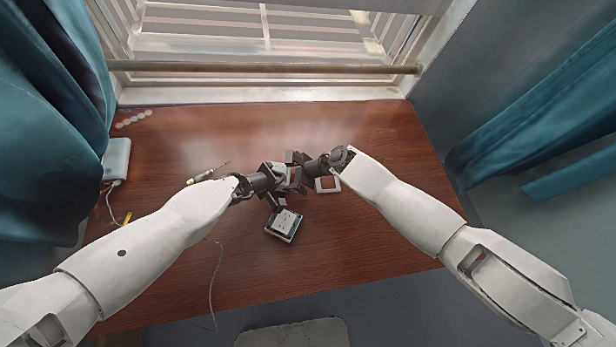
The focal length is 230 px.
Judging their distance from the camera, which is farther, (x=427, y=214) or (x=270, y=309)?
(x=270, y=309)

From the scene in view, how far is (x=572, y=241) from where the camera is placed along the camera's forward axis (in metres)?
1.239

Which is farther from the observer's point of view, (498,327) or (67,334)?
(498,327)

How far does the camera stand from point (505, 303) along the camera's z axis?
1.191ft

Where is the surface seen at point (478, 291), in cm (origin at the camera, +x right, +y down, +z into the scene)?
(28.4, 19.7, 39.6)

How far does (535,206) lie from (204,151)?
180.0 centimetres

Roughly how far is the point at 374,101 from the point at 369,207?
501 millimetres

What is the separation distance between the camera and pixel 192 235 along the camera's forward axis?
431 millimetres

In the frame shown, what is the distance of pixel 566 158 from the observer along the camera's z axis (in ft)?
4.031

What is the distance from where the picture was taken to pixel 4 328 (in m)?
0.224

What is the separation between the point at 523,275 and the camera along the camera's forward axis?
14.46 inches

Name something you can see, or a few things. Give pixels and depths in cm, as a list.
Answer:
- white outlet box [285,227]: 68.7 cm
- long rail [385,69]: 91.7 cm

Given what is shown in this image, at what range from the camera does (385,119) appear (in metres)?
1.000

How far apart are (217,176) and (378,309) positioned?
1194 mm

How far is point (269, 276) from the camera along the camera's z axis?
659mm

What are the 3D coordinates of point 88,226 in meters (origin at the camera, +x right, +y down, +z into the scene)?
(-0.619, 0.148, 0.640)

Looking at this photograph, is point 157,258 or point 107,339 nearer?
point 157,258

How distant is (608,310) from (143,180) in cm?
207.7
